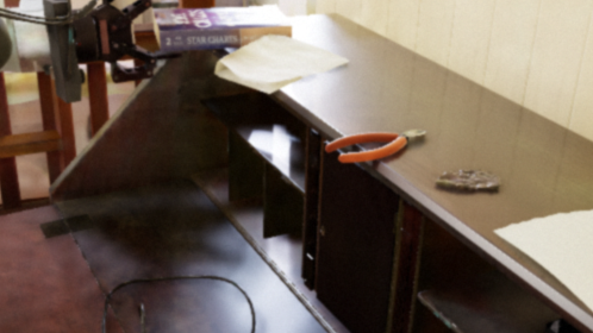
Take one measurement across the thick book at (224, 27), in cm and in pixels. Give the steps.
Real span: about 19.8 cm
Endpoints: (153, 30), (291, 25)
Span in pixels = sqrt((291 - 153)^2 + (30 - 25)^2) = 138 px
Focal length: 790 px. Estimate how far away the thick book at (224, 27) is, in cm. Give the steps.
Depth = focal length * real span / span in pixels = 790 * 19.8 / 138 = 113.3 cm
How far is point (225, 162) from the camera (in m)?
1.353
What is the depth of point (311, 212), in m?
1.000
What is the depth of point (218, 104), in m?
1.262
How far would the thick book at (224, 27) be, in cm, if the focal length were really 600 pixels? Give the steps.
Depth = focal length * real span / span in pixels = 600 * 19.8 / 138 = 86.1 cm
